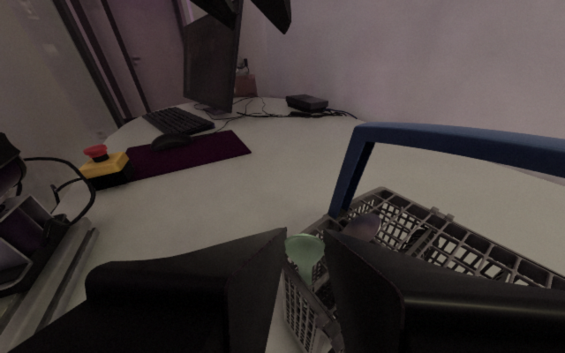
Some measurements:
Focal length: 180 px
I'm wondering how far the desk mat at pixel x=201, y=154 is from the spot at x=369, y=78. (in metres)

0.726 metres

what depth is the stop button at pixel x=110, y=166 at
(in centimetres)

40.5 centimetres

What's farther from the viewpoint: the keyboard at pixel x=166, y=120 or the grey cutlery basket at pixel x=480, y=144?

the keyboard

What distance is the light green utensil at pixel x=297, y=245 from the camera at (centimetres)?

11.2 centimetres

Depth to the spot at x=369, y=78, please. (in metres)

0.762 metres

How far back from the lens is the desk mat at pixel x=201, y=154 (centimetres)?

55.8 centimetres

